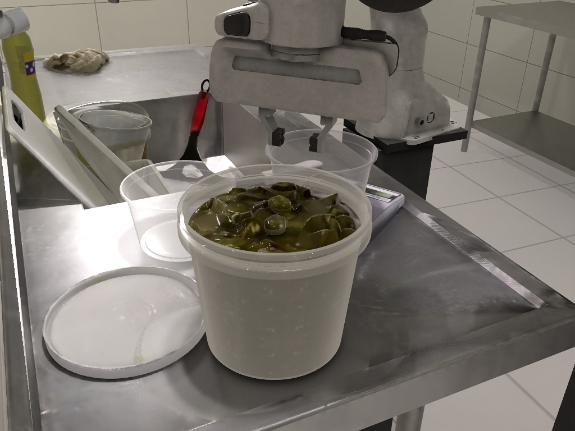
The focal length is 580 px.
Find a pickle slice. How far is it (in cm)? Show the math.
Pixel: (274, 227)
Edge pixels: (263, 224), (287, 224)
Span in pixels = 287 − 263 = 24 px
Actual span ≈ 2.4 cm
Distance from the camera = focal length × actual span / span in pixels = 580 × 2.4 / 24 = 58.0 cm
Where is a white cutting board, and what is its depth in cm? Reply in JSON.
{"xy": [66, 173], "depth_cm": 95.8}
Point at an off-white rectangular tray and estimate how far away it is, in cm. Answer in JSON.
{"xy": [95, 147], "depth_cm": 105.8}
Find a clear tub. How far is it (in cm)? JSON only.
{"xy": [136, 108], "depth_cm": 137.9}
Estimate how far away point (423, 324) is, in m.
0.687
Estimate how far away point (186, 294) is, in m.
0.718
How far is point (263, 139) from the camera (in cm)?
128.7
